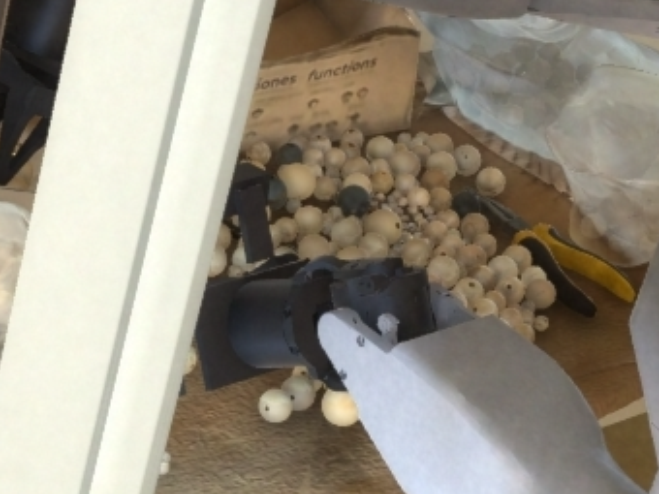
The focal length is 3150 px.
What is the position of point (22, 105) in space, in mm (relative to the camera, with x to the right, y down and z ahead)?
(-215, -99, 2208)

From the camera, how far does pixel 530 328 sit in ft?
8.035

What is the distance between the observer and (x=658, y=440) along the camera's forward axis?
2047 mm

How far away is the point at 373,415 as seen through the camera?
1.928 m

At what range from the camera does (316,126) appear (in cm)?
261.3

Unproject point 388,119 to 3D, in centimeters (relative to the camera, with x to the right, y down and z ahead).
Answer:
(5.0, -10.8, 265.8)

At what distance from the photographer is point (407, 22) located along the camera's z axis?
2620mm

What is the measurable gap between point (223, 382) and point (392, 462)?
16.0 centimetres

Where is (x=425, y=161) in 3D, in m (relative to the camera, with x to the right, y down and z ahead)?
(0.080, -0.071, 2.628)

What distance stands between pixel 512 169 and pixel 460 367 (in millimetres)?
771

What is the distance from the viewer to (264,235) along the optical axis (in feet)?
6.710

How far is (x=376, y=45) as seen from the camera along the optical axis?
258.1 cm

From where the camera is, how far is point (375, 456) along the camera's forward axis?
2.302m

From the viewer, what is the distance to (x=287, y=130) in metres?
2.596
